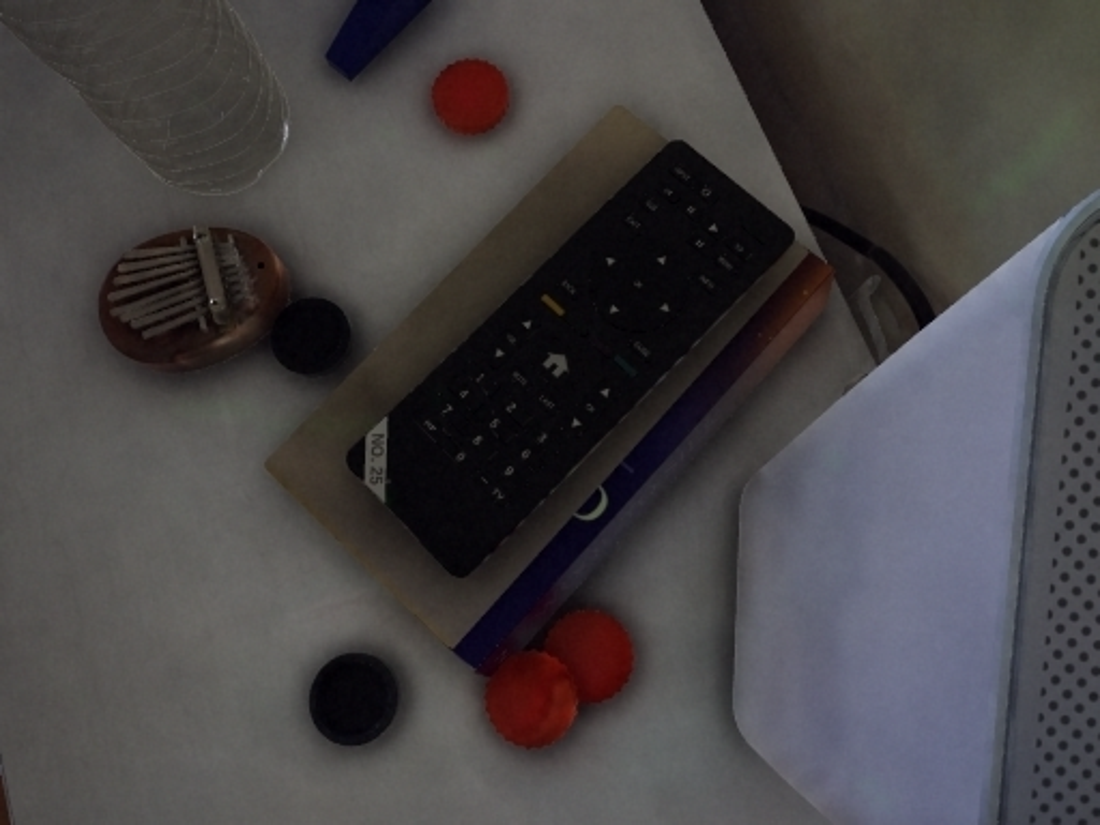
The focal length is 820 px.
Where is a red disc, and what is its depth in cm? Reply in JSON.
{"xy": [469, 102], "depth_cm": 34.3}
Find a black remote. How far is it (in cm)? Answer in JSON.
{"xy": [488, 407], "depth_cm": 26.5}
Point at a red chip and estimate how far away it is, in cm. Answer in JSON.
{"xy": [542, 695], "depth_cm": 28.4}
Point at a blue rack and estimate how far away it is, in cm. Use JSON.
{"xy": [357, 39], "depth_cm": 34.6}
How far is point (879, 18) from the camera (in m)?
0.307
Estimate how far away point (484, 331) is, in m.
0.271
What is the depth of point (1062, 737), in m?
0.103
